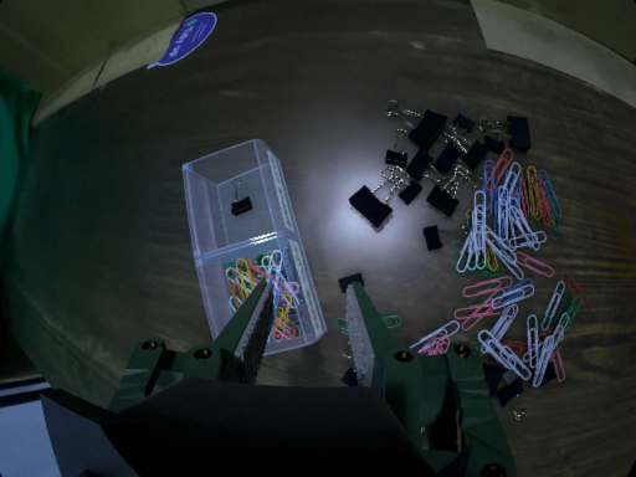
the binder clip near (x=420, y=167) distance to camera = 215 mm
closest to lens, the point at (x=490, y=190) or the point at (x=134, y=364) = The point at (x=134, y=364)
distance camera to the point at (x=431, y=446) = 64 mm
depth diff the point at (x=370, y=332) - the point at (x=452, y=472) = 86 mm
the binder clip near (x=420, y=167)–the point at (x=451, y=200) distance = 39 mm
